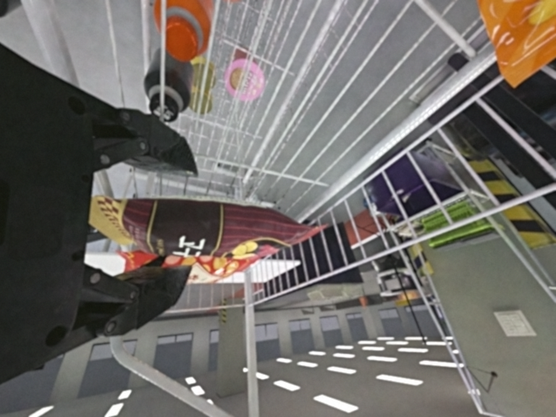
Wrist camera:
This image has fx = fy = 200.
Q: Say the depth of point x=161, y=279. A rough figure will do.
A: 5 inches.
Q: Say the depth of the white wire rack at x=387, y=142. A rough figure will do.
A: 8 inches.
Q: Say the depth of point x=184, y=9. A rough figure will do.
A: 9 inches.
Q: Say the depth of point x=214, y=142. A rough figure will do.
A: 48 inches.
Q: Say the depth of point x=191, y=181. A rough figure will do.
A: 59 inches.
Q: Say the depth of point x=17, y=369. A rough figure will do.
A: 2 inches.
